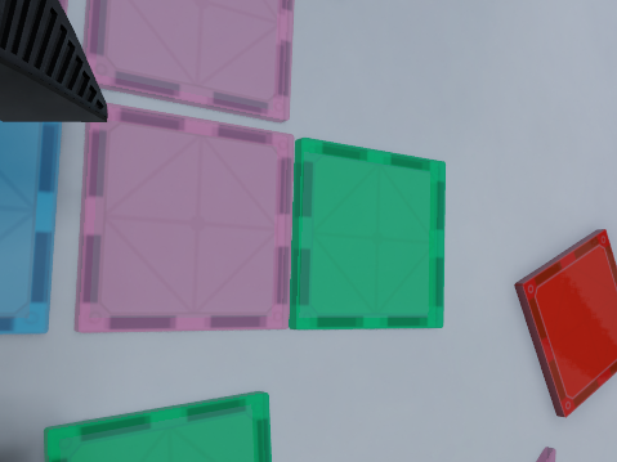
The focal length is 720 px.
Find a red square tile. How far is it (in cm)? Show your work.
Position in the image: (585, 357)
Opposite edges: (559, 254), (601, 385)
Size in the image = sqrt((601 - 559)^2 + (385 - 254)^2) = 138 px
Physical size ≈ 7.6 cm
Depth = focal length * physical size / size in the image = 720 * 7.6 / 138 = 39.7 cm
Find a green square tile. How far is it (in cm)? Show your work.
Position in the image: (396, 210)
Opposite edges: (366, 329), (368, 148)
Size in the image = sqrt((368 - 366)^2 + (329 - 148)^2) = 181 px
Physical size ≈ 7.5 cm
Depth = focal length * physical size / size in the image = 720 * 7.5 / 181 = 29.8 cm
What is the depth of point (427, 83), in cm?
33.1
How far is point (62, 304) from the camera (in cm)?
22.9
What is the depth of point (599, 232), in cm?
39.4
